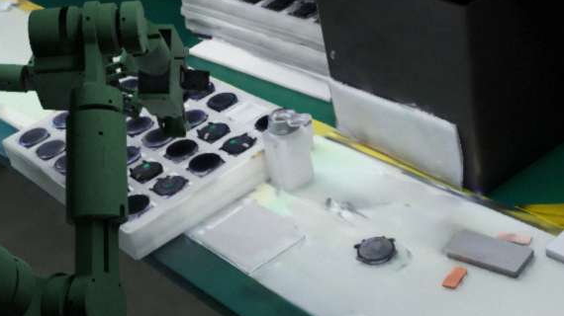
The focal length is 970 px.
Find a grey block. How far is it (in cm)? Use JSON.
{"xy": [491, 257], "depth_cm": 120.7}
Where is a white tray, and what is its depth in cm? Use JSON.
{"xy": [214, 186], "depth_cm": 140.8}
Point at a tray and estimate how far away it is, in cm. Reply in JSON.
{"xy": [211, 9], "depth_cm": 184.9}
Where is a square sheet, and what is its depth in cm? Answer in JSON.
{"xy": [243, 229], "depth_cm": 137.2}
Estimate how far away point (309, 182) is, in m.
1.442
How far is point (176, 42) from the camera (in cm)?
118.4
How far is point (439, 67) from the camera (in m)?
1.268
